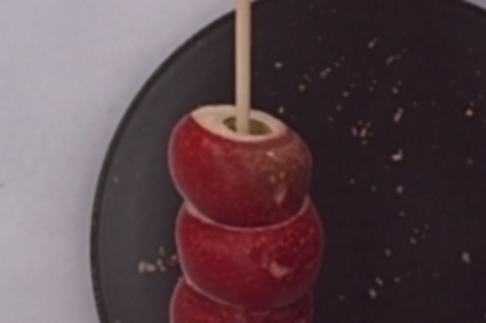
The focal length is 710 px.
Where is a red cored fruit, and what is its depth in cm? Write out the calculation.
Position in the image: (278, 258)
Edges: (179, 256), (322, 249)
Span in the image = √((322 − 179)² + (256 − 249)²) = 143 px
Real span ≈ 2.9 cm
Distance from the camera = focal length × real span ÷ span in the image = 710 × 2.9 ÷ 143 = 14.4 cm
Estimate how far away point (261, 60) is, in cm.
29.4
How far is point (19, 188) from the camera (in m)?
0.29
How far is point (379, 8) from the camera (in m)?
0.30
